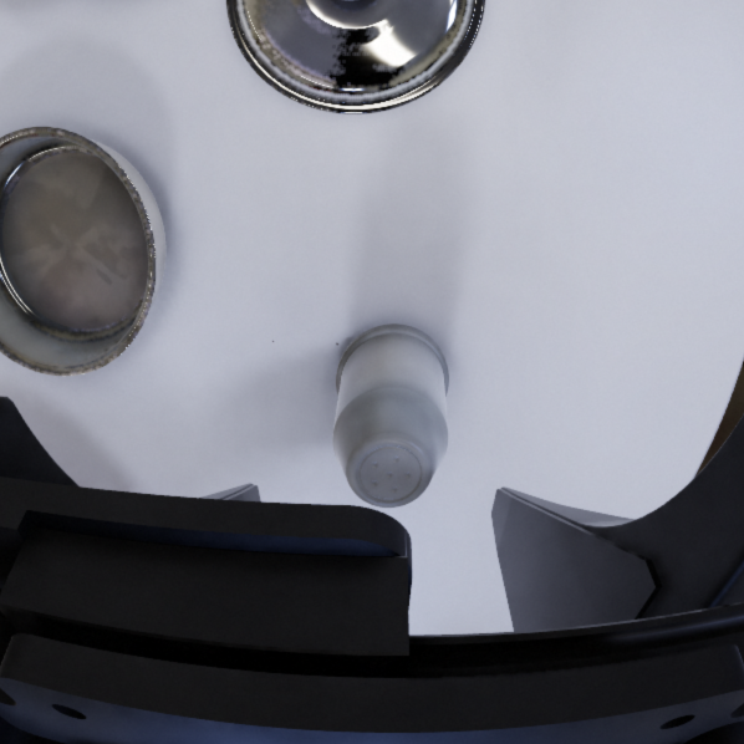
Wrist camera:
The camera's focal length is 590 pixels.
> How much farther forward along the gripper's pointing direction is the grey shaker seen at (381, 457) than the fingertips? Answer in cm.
roughly 1.4 centimeters
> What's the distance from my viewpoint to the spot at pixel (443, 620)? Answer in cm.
roughly 28.1 centimeters
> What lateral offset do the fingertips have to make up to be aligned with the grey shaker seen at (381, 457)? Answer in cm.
0.1 centimeters right
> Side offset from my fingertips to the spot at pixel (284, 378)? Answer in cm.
3.8 centimeters left
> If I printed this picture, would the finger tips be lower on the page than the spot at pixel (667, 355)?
yes
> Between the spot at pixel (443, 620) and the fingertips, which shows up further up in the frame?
the fingertips
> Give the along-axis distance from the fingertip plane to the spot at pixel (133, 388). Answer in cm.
roughly 8.1 centimeters
